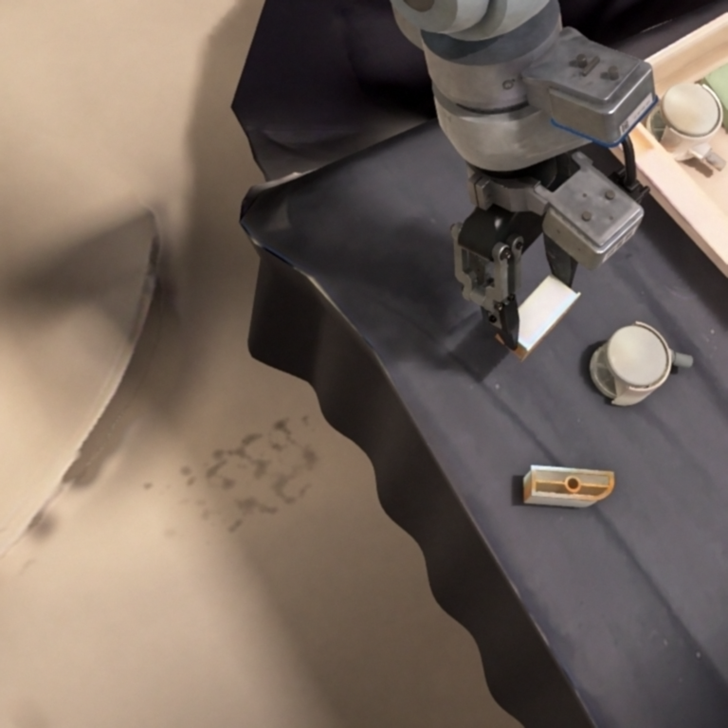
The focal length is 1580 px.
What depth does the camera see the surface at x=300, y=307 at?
117.8 cm
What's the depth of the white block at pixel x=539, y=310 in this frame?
102.9 cm
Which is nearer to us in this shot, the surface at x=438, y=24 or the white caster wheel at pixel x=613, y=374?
the surface at x=438, y=24
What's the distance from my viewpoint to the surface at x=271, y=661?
138.3 cm
